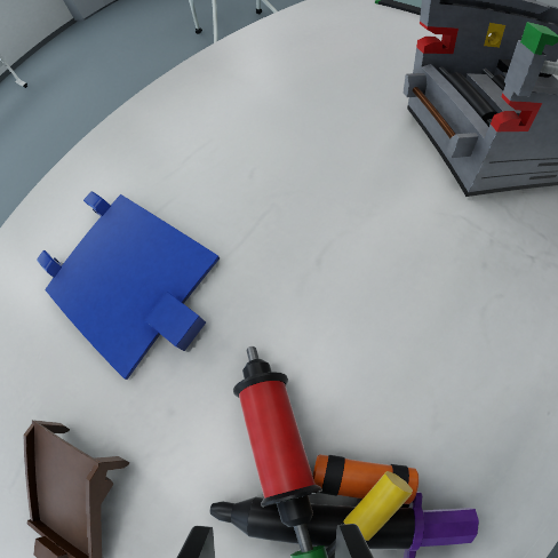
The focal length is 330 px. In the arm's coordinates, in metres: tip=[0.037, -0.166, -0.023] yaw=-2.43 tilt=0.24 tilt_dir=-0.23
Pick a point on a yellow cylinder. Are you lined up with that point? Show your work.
Yellow cylinder: pixel (391, 492)
Spot straight below the gripper: (291, 511)
Offset right in the image ≈ 0.045 m
Offset up in the image ≈ 0.010 m
Image right, in the arm's axes = (cos(yaw), sin(yaw)) = (cos(-2.43), sin(-2.43)) = (-0.757, -0.653)
Image up, in the arm's axes = (-sin(yaw), cos(yaw)) = (0.653, -0.757)
Move = offset right × image right + offset up × image up = 0.045 × (-0.757, -0.653) + 0.010 × (0.653, -0.757) = (-0.028, -0.037) m
Goal = tip + move = (0.037, -0.166) + (-0.028, -0.037) = (0.009, -0.203) m
Length of the move = √((-0.028)² + (-0.037)²) = 0.046 m
Lined up (within 0.02 m)? 0.046 ≥ 0.02, so no
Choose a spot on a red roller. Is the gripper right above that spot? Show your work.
Red roller: pixel (260, 412)
Spot straight below the gripper: (291, 511)
Offset right in the image ≈ -0.016 m
Offset up in the image ≈ 0.048 m
Image right, in the arm's axes = (cos(yaw), sin(yaw)) = (cos(-2.43), sin(-2.43)) = (-0.757, -0.653)
Image up, in the arm's axes = (-sin(yaw), cos(yaw)) = (0.653, -0.757)
Move = offset right × image right + offset up × image up = -0.016 × (-0.757, -0.653) + 0.048 × (0.653, -0.757) = (0.043, -0.026) m
Goal = tip + move = (0.037, -0.166) + (0.043, -0.026) = (0.080, -0.192) m
Length of the move = √(0.043² + (-0.026)²) = 0.050 m
Lined up (within 0.02 m)? 0.050 ≥ 0.02, so no
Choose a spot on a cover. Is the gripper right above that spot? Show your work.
Cover: pixel (143, 280)
Spot straight below the gripper: (291, 511)
Offset right in the image ≈ -0.107 m
Offset up in the image ≈ 0.138 m
Image right, in the arm's axes = (cos(yaw), sin(yaw)) = (cos(-2.43), sin(-2.43)) = (-0.757, -0.653)
Image up, in the arm's axes = (-sin(yaw), cos(yaw)) = (0.653, -0.757)
Move = offset right × image right + offset up × image up = -0.107 × (-0.757, -0.653) + 0.138 × (0.653, -0.757) = (0.171, -0.035) m
Goal = tip + move = (0.037, -0.166) + (0.171, -0.035) = (0.208, -0.201) m
Length of the move = √(0.171² + (-0.035)²) = 0.175 m
Lined up (within 0.02 m)? 0.175 ≥ 0.02, so no
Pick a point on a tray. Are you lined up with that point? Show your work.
Tray: pixel (71, 509)
Spot straight below the gripper: (291, 511)
Offset right in the image ≈ -0.146 m
Offset up in the image ≈ -0.026 m
Image right, in the arm's axes = (cos(yaw), sin(yaw)) = (cos(-2.43), sin(-2.43)) = (-0.757, -0.653)
Image up, in the arm's axes = (-sin(yaw), cos(yaw)) = (0.653, -0.757)
Move = offset right × image right + offset up × image up = -0.146 × (-0.757, -0.653) + (-0.026) × (0.653, -0.757) = (0.094, 0.115) m
Goal = tip + move = (0.037, -0.166) + (0.094, 0.115) = (0.131, -0.051) m
Length of the move = √(0.094² + 0.115²) = 0.149 m
Lined up (within 0.02 m)? 0.149 ≥ 0.02, so no
